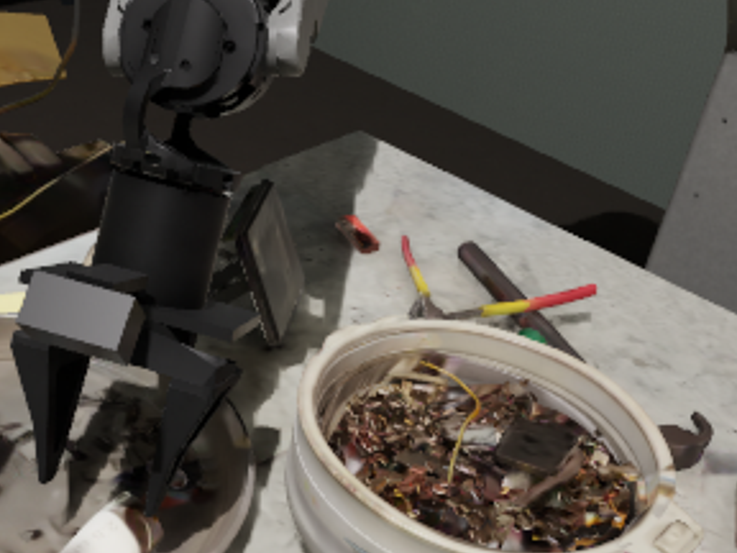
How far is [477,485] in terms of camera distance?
583 millimetres

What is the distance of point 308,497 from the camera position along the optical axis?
54.3 centimetres

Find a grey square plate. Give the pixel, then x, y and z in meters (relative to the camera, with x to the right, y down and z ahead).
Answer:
(267, 236), at (-0.067, -0.026, 0.712)

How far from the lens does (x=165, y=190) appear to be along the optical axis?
475mm

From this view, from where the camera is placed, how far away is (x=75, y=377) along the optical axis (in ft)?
1.73

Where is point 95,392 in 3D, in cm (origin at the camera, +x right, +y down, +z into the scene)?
(-16.3, 7.0, 64.1)

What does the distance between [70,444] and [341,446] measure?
151mm

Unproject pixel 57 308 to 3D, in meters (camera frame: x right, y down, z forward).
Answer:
(-0.119, 0.012, 0.409)

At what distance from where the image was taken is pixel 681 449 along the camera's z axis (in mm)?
677

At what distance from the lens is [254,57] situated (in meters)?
0.47

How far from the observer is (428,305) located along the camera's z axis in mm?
780

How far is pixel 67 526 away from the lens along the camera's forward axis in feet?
1.81
